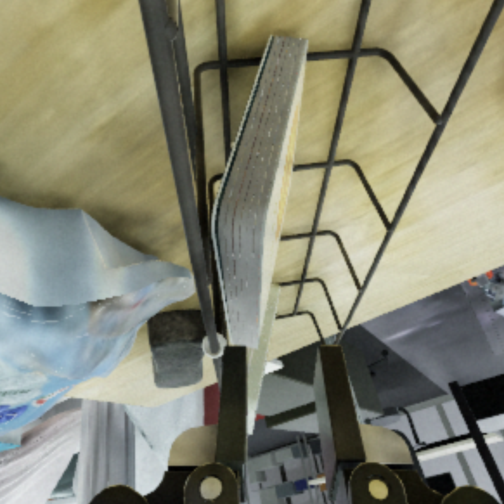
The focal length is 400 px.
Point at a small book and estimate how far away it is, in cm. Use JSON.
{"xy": [253, 257], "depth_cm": 11.7}
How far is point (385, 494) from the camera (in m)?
0.09
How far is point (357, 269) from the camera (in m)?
0.35
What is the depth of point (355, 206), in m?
0.28
